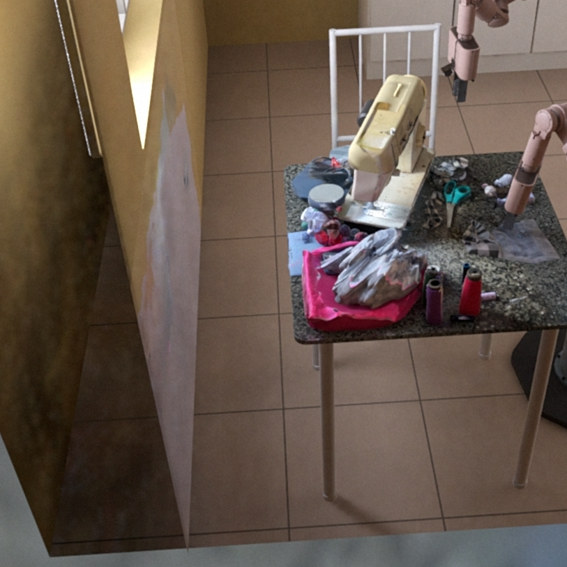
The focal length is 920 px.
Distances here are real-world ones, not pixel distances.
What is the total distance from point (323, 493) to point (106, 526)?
0.65m

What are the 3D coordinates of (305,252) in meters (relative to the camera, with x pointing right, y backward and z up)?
(0.055, -2.306, 0.079)

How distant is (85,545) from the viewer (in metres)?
2.66

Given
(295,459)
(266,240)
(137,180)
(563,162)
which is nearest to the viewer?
(137,180)

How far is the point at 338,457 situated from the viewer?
9.339 ft

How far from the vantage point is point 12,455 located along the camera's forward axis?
7.718 ft

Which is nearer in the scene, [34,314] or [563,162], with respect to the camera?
[34,314]

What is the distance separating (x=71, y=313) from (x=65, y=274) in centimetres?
13.8

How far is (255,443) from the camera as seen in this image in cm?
290.6

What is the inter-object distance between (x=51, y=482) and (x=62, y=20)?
1372 mm

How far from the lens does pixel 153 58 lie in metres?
2.59

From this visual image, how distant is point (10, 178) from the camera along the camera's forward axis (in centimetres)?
247.8

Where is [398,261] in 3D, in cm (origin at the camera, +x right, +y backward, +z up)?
(27.1, -215.1, 5.3)

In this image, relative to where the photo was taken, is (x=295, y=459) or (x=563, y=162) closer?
(x=295, y=459)

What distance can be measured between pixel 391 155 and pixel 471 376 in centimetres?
107.9

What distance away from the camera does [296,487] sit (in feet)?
9.10

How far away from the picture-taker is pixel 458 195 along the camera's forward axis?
2519mm

